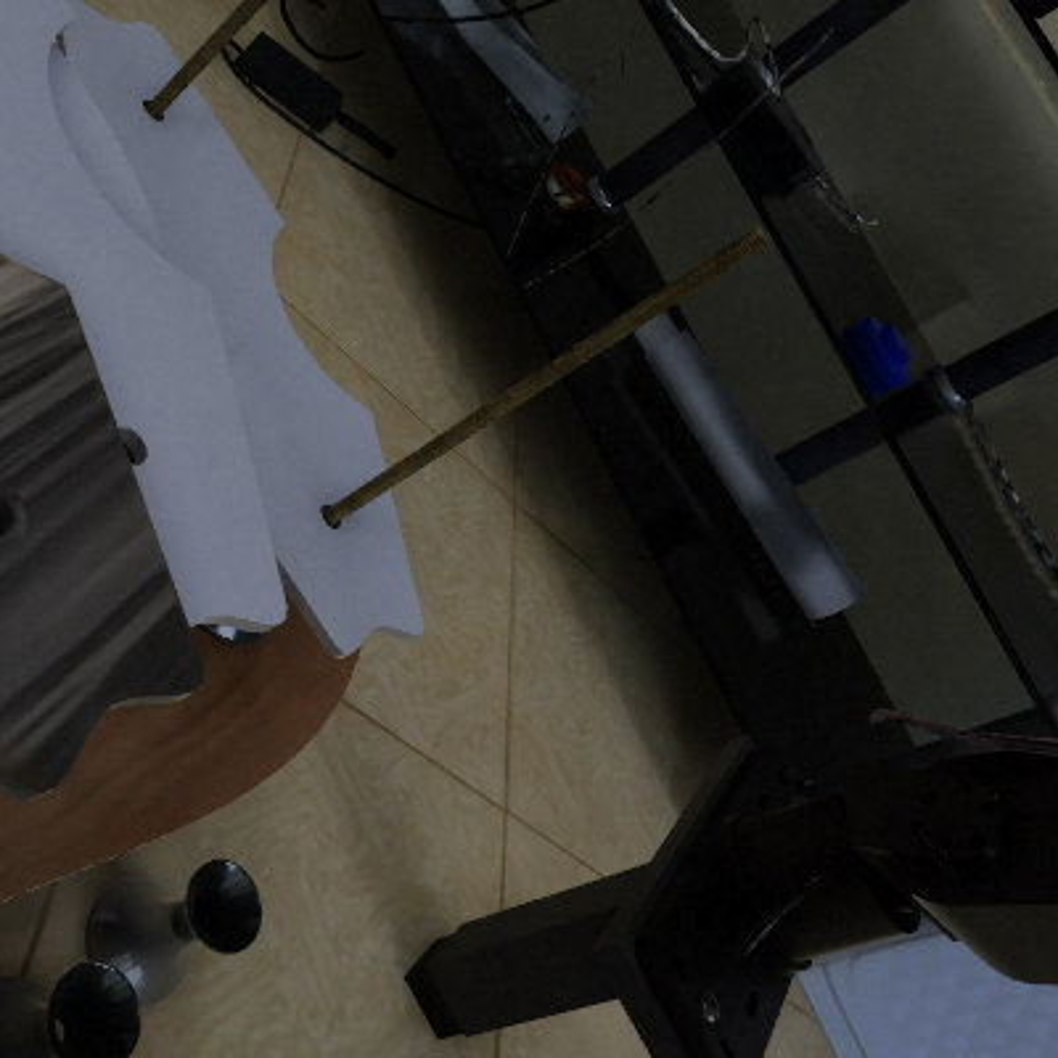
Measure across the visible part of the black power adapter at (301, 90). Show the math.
Actual span ≈ 9.9 cm
Edges: (245, 47), (338, 118)
Span in the image = √((338 − 245)² + (118 − 47)²) = 117 px
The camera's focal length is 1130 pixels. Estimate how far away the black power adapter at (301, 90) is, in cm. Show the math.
Depth = focal length × actual span ÷ span in the image = 1130 × 9.9 ÷ 117 = 95.6 cm
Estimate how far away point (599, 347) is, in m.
0.37
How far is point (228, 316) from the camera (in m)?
0.45
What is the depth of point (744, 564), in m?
0.99
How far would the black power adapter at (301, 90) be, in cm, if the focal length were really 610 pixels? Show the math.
Depth = focal length × actual span ÷ span in the image = 610 × 9.9 ÷ 117 = 51.6 cm
